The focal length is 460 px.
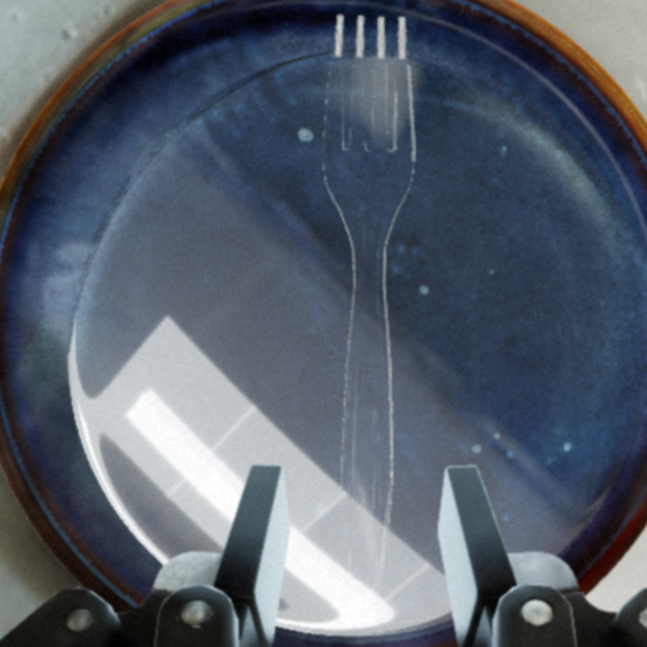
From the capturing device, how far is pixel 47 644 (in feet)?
0.155

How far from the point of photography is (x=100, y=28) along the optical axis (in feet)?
0.333

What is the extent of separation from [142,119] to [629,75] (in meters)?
0.171

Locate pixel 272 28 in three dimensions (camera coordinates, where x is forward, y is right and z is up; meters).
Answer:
(0.115, -0.016, 0.086)

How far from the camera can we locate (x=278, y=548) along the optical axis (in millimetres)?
88

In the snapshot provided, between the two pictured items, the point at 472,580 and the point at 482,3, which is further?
the point at 482,3

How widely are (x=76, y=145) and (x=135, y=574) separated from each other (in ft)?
0.438

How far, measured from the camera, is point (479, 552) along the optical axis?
0.069 metres

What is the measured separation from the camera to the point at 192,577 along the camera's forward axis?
69 mm

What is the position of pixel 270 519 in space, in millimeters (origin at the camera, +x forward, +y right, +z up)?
(82, -11, -37)

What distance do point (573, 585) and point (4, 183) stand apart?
0.547 feet

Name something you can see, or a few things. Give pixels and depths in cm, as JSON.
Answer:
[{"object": "clear plastic fork", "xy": [367, 344], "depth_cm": 11.1}]

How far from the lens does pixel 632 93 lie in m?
0.129

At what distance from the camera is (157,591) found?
0.067 meters

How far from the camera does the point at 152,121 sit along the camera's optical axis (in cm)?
12.1

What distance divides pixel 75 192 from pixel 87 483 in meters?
0.089

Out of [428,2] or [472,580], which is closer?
[472,580]
